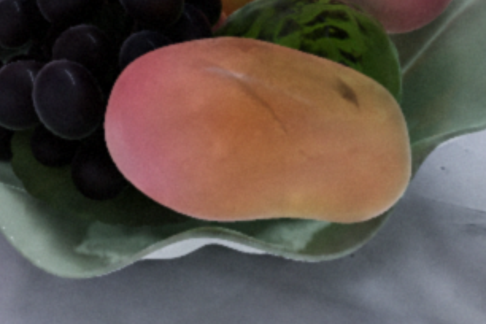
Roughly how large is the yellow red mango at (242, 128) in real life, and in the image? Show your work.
Real size ≈ 7.6 cm
Edge pixels: (105, 127), (407, 131)
Apparent size = sqrt((407 - 105)^2 + (131 - 127)^2) = 302 px
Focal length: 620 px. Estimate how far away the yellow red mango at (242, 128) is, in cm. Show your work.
Distance = focal length * real size / apparent size = 620 * 7.6 / 302 = 15.6 cm
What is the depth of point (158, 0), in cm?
17.5
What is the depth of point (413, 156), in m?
0.177
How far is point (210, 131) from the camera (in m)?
0.141
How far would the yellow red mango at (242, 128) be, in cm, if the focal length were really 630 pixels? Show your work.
Distance = focal length * real size / apparent size = 630 * 7.6 / 302 = 15.9 cm
